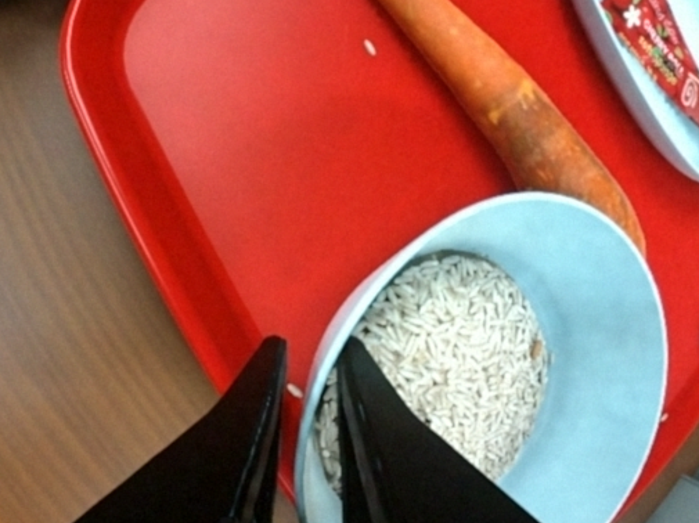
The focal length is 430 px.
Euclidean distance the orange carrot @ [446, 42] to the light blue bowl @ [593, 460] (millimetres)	148
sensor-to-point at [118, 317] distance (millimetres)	114
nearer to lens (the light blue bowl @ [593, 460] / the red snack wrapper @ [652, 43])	light blue bowl
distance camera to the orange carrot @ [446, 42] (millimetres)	121
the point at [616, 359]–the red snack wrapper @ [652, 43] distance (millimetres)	164
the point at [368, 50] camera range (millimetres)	130
